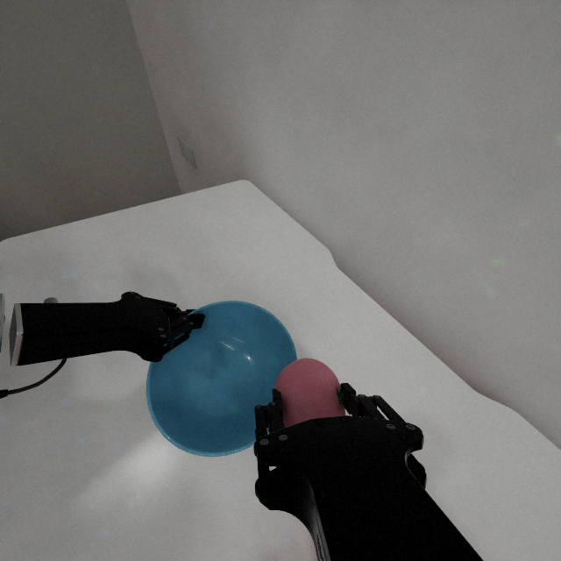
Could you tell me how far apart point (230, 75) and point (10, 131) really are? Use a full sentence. In the real scene, point (230, 75) and point (10, 131) are separated by 112.6 cm, point to point.
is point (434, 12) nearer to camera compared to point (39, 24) Yep
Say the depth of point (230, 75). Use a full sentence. From where the picture was taken, point (230, 75) is about 56.4 cm away.
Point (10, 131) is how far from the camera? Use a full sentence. Relative to the camera, point (10, 131) sits at a depth of 94.3 cm.
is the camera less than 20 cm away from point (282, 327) Nope
